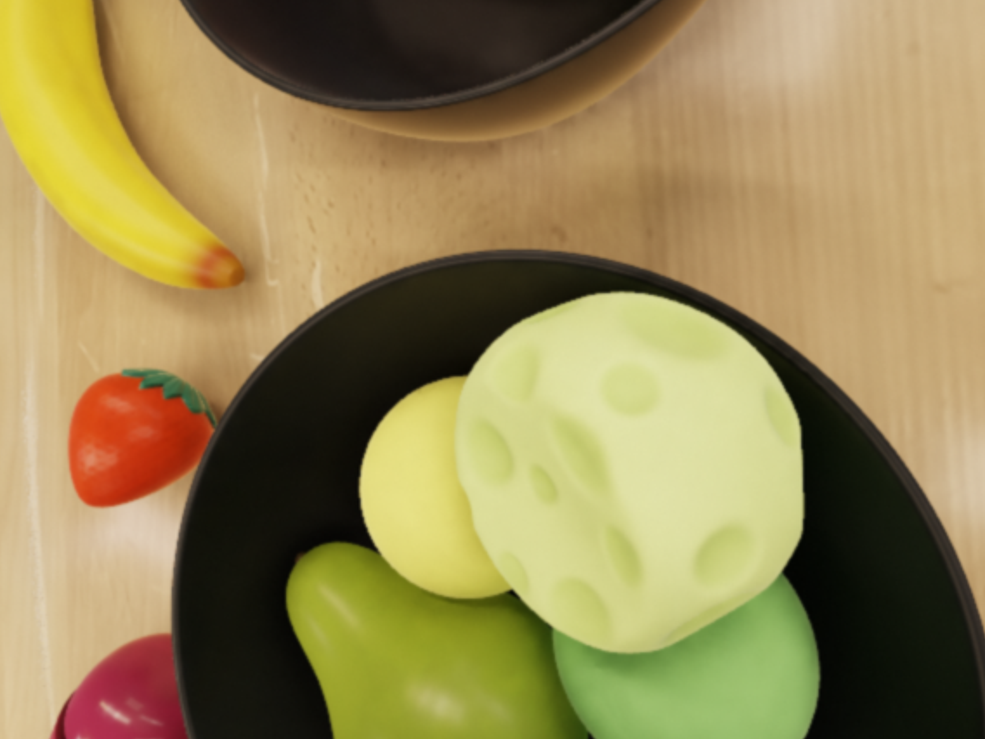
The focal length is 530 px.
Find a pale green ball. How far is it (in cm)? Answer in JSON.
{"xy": [625, 503], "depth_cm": 7.1}
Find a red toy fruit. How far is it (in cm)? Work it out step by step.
Position in the image: (134, 415)
Edges: (118, 373), (157, 490)
Apparent size = sqrt((157 - 118)^2 + (490 - 373)^2) = 123 px
Physical size: about 4.3 cm
Distance = focal length * physical size / apparent size = 530 * 4.3 / 123 = 18.5 cm
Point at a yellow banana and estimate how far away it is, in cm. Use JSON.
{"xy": [68, 84], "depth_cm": 20.1}
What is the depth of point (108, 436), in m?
0.172
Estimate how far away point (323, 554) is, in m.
0.152
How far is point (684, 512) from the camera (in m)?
0.070
